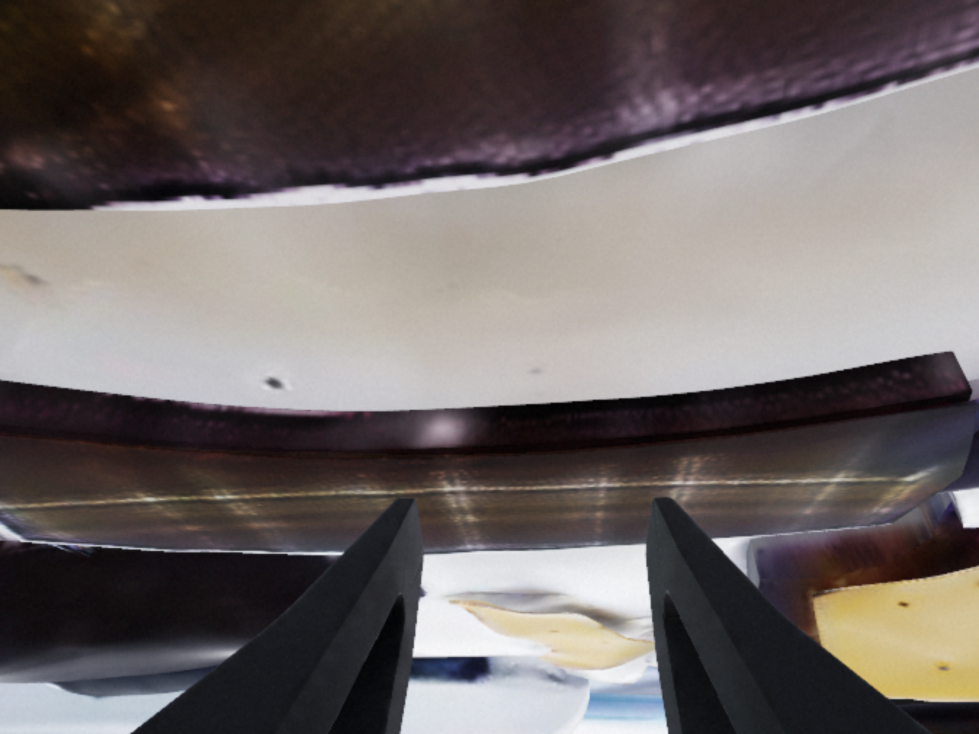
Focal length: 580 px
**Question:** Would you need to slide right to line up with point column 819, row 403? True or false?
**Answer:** true

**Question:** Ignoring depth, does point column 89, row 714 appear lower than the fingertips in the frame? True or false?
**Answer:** true

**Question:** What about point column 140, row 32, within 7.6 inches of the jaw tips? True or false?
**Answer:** true

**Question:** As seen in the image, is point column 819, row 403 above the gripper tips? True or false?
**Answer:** true

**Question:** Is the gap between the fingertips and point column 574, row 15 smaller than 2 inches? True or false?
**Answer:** false

